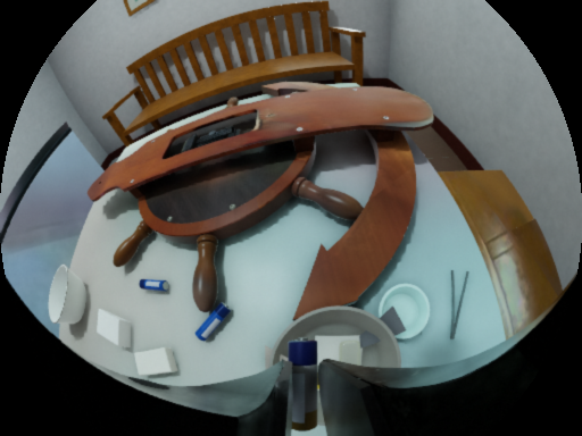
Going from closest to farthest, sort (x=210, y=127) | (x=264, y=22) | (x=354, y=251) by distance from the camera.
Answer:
1. (x=354, y=251)
2. (x=210, y=127)
3. (x=264, y=22)

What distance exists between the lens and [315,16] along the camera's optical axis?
1043mm

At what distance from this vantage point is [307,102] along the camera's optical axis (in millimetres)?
289

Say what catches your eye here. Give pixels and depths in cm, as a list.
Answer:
- small blue battery (209,321): 17.6 cm
- white round bowl (77,293): 19.8 cm
- grey tweezers (452,282): 16.4 cm

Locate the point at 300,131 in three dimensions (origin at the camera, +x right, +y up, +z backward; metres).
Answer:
(0.012, 0.112, -0.243)

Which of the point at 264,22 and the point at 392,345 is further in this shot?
the point at 264,22

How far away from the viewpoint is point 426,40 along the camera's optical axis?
779 millimetres

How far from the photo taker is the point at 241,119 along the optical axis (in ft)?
1.173

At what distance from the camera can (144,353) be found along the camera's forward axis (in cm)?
15.7

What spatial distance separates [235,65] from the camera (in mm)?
1367

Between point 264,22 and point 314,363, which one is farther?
point 264,22

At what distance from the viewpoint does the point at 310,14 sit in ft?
3.360

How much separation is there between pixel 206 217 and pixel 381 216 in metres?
0.204

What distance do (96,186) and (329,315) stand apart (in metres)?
0.525

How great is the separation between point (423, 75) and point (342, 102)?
4.891 ft

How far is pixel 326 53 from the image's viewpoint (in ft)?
4.032

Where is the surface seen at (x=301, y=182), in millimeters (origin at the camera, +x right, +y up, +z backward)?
(13, 44, -242)

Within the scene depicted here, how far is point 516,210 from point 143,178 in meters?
1.026
